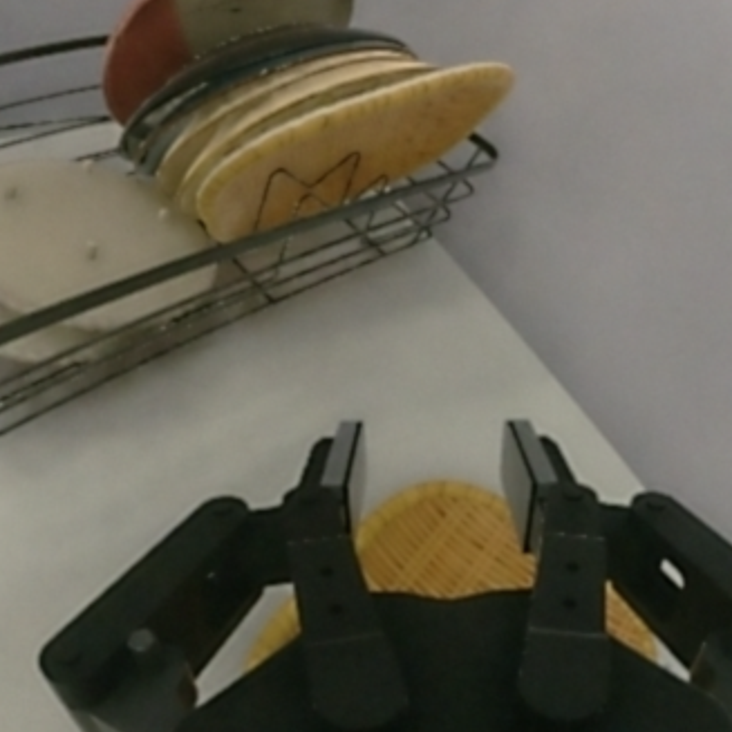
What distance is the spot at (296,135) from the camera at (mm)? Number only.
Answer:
225
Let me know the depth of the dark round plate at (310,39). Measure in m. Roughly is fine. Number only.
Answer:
0.26
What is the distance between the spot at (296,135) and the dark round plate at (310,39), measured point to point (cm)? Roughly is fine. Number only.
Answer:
8
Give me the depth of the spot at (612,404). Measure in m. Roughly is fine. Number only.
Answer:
0.39
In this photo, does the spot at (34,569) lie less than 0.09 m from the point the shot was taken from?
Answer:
nope
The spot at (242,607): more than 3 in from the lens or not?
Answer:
yep
